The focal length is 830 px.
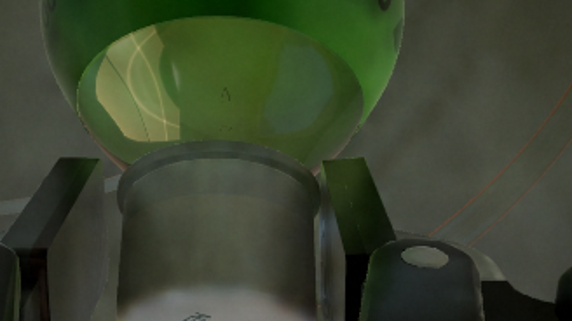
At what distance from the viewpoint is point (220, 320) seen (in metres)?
0.118

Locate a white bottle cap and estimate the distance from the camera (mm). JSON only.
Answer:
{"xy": [175, 269], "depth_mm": 112}

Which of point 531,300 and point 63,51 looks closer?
point 531,300

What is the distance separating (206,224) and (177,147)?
0.013 metres

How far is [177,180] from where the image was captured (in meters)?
0.119

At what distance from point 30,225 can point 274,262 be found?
0.033 meters

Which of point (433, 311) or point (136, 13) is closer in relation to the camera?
point (433, 311)

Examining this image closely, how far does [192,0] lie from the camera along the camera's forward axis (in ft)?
0.401

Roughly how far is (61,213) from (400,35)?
70 millimetres

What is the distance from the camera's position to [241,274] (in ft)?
0.365

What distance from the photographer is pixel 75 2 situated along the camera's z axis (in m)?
0.130

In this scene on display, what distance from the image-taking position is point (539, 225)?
0.198m

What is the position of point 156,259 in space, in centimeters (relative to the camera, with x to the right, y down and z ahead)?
(-1.8, 1.4, 11.4)

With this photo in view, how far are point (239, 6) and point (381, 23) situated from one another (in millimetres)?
27

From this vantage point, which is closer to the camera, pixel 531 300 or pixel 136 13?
pixel 531 300

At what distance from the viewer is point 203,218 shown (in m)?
0.115

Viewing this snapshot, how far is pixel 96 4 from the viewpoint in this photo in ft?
0.418

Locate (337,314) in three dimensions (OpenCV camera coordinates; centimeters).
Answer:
(0.7, 2.0, 10.8)
